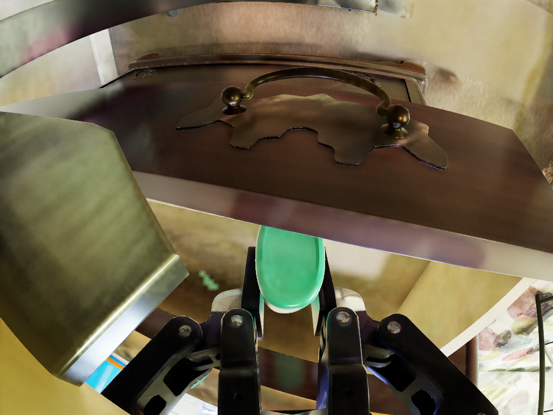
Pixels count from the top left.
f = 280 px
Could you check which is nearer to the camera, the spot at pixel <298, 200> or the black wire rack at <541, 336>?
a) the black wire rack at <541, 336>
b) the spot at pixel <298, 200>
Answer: b
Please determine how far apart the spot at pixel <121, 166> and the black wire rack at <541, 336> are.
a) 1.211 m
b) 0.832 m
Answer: b
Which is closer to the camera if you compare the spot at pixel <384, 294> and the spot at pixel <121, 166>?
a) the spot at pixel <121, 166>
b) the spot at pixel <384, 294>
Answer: a
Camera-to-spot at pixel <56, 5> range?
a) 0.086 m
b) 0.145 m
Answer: b
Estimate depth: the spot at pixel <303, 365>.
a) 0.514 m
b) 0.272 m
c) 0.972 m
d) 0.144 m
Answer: d
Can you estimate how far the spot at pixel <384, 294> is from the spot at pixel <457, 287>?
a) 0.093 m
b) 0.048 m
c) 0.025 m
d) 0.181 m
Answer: a
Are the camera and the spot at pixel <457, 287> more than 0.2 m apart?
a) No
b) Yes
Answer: a
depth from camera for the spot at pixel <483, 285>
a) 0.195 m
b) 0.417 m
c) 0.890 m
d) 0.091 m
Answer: d
